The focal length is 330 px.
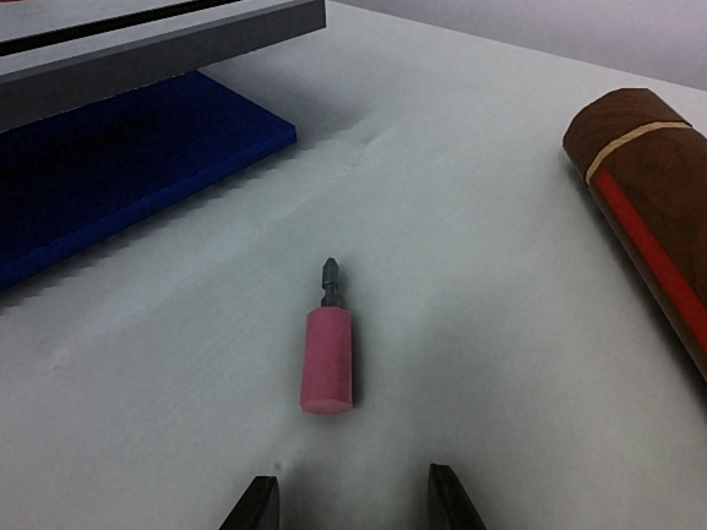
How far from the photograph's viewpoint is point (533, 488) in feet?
0.33

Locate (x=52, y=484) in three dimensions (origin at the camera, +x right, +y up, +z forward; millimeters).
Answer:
(-89, -65, 100)

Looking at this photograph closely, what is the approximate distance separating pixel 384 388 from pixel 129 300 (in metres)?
0.11

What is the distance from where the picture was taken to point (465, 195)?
0.593ft

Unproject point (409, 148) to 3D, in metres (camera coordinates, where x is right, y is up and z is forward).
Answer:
(0.036, 0.074, 0.209)

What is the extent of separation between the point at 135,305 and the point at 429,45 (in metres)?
0.34

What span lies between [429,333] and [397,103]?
189 mm

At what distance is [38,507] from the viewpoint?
9.6cm

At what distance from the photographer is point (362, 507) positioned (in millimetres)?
96

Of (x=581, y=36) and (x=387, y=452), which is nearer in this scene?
(x=387, y=452)

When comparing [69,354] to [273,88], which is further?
[273,88]

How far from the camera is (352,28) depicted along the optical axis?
0.35 m

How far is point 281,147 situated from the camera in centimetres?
20.3

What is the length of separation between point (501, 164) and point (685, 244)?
0.10 metres

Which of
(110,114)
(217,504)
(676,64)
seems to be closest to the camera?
(217,504)

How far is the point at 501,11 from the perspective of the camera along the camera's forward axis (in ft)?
1.10

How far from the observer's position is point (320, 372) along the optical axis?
10.3cm
